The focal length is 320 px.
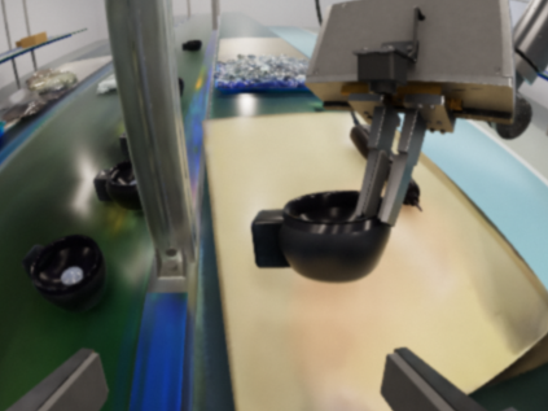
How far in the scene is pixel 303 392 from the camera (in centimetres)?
19.4

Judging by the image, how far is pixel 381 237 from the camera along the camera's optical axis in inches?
7.64

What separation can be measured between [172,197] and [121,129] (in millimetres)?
450

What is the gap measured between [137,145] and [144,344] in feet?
0.550

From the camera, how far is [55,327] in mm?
244

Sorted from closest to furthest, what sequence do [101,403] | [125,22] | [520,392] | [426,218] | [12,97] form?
[101,403] → [125,22] → [520,392] → [426,218] → [12,97]

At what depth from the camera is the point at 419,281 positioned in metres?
0.285

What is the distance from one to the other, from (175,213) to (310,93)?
647 millimetres

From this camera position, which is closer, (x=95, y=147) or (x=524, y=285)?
(x=524, y=285)

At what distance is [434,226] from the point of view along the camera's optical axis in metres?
0.355

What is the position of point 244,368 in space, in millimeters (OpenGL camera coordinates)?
(-19, -114, -205)

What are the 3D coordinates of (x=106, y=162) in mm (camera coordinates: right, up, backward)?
(-288, 75, -500)

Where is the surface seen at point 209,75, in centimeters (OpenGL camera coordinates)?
(-20.1, 41.6, -95.7)

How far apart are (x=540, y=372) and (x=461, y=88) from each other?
0.940 ft

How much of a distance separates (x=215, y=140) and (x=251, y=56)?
590mm

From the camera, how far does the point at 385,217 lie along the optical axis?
0.603 ft

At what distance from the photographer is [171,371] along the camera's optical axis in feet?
0.738

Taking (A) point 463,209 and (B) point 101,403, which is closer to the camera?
(B) point 101,403

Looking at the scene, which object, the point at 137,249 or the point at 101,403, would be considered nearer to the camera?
the point at 101,403

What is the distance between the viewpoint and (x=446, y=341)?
0.756 feet

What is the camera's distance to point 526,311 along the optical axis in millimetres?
251

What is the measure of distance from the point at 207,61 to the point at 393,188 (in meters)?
1.162

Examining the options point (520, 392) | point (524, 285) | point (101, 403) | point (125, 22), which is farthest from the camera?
point (524, 285)
